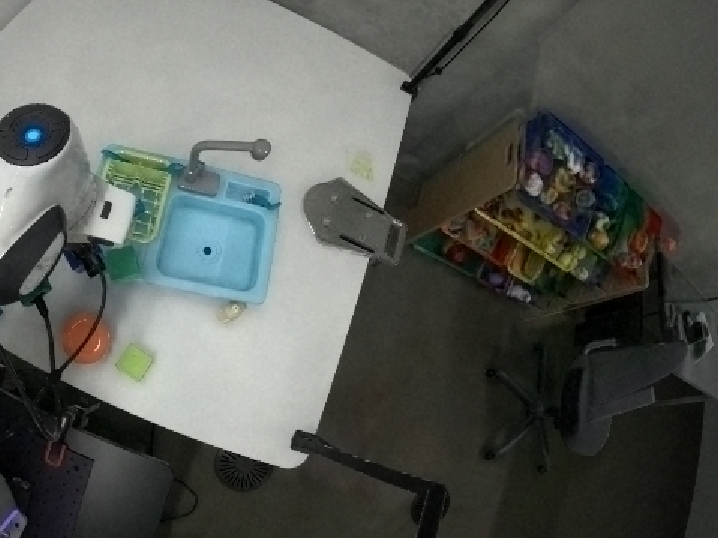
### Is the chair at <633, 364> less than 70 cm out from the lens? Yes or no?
no

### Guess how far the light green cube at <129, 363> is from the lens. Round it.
68 cm

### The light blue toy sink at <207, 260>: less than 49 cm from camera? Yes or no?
no

